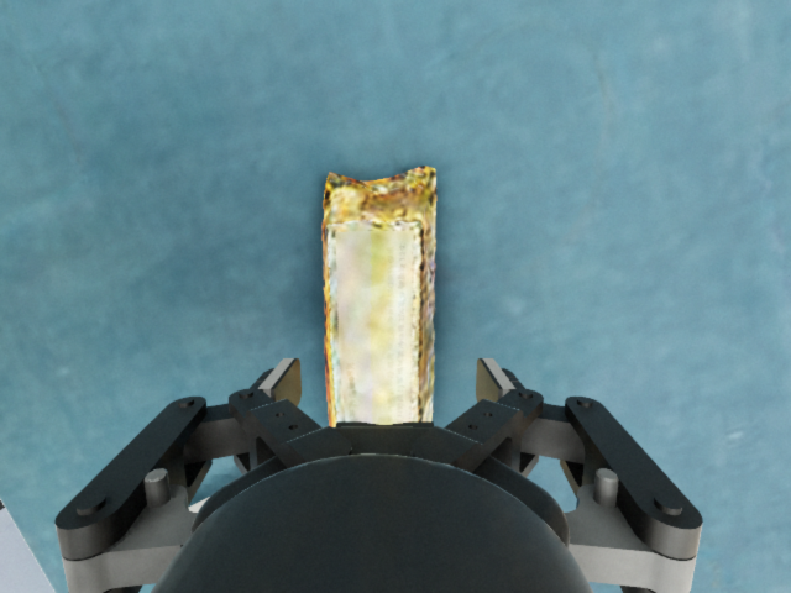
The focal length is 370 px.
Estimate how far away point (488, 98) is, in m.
0.206
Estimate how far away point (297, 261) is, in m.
0.222
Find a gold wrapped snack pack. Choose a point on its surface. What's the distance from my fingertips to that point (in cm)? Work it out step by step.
Where the fingertips would meet: pixel (388, 372), depth ~ 18.4 cm
Gold wrapped snack pack: pixel (362, 368), depth ~ 20.3 cm
Forward = object depth - fingertip depth = 20.3 - 18.4 = 1.9 cm
Right of the fingertips ~ -1.5 cm
Down from the fingertips ~ 0.2 cm
Straight-line distance = sqrt(forward**2 + right**2 + down**2) = sqrt(1.9**2 + (-1.5)**2 + 0.2**2) = 2.4 cm
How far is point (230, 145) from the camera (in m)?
0.210
